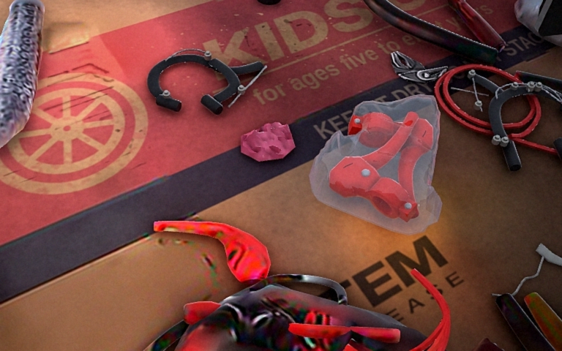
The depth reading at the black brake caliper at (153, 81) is 65.9 centimeters.
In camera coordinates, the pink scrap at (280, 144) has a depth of 61.3 centimeters.
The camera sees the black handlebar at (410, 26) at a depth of 71.8 centimeters.
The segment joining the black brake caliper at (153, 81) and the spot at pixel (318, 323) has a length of 34.2 centimeters.
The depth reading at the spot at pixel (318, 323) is 46.0 centimeters.
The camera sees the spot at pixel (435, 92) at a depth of 68.3 centimeters.
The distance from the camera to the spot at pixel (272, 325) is 45.0 centimeters.
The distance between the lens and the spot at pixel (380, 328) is 45.4 centimeters.
